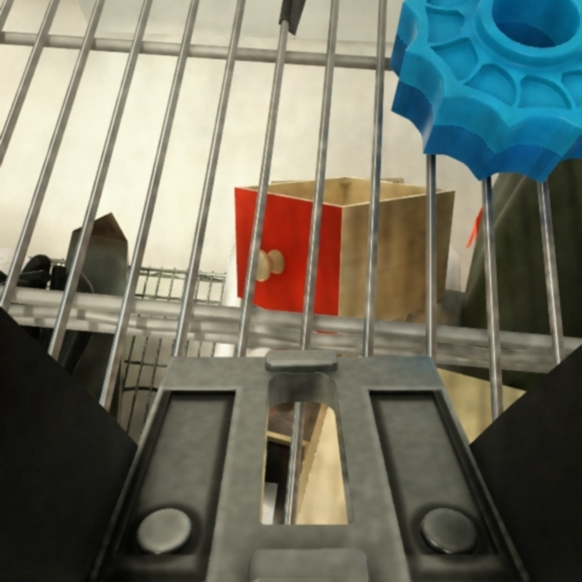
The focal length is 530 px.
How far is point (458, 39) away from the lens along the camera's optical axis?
0.559ft

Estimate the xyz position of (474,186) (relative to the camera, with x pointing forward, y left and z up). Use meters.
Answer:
(1.007, -0.349, 0.198)

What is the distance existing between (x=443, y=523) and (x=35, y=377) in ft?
0.131

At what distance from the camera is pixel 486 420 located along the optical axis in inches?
14.10

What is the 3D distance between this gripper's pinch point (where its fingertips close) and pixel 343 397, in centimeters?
1.4

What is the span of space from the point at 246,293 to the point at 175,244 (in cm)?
81.8

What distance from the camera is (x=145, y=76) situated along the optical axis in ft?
3.648

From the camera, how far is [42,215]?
0.988m

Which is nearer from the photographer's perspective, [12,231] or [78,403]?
[78,403]

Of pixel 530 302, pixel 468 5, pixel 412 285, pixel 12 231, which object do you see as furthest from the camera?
pixel 12 231

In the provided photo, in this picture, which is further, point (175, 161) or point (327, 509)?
point (175, 161)

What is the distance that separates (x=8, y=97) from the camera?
3.587 feet

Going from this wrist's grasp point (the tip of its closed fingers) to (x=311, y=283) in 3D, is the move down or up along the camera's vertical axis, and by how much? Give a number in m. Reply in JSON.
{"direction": "up", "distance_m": 0.029}

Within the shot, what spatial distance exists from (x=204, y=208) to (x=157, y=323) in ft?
0.146

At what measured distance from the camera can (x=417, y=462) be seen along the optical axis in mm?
61

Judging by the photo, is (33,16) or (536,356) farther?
(33,16)

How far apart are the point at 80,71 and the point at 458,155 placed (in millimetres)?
151

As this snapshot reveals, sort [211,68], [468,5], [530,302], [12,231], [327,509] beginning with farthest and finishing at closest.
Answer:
[211,68], [12,231], [530,302], [327,509], [468,5]

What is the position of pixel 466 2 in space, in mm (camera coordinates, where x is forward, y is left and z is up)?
(179, -60, 98)

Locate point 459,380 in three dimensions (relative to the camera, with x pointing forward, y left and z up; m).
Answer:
(0.371, -0.118, -0.063)

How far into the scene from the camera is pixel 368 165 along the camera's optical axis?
3.368ft

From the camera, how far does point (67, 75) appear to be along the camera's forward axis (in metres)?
1.115

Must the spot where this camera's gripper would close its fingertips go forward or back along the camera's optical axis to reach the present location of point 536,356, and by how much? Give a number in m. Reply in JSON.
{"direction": "forward", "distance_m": 0.115}

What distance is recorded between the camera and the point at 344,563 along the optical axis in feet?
0.152

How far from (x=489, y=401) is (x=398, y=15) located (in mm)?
957

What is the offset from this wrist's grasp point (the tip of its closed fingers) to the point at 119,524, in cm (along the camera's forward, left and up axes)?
(-1.6, 1.7, 0.3)
